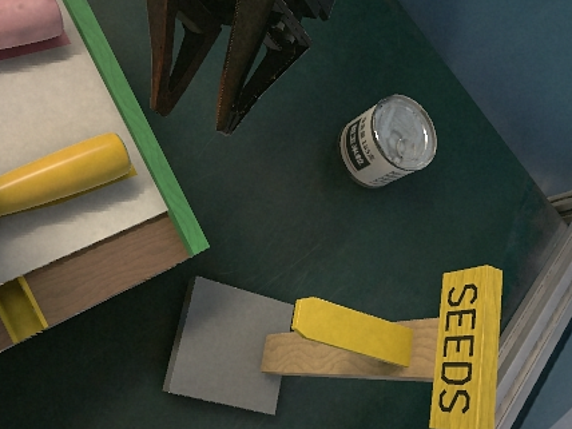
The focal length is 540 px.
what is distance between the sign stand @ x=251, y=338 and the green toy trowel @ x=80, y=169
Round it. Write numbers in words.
Twenty centimetres
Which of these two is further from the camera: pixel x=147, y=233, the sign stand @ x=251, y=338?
The sign stand @ x=251, y=338
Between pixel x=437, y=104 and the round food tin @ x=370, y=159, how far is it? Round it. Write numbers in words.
Seventeen centimetres
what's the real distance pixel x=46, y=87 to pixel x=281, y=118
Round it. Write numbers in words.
Twenty-four centimetres
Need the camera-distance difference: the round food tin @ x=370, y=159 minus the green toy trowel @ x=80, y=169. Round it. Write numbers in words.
Twenty-one centimetres
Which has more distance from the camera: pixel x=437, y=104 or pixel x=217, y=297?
Pixel x=437, y=104
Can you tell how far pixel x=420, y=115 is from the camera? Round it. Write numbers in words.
Fifty-three centimetres
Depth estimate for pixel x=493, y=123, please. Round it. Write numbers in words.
Seventy-three centimetres
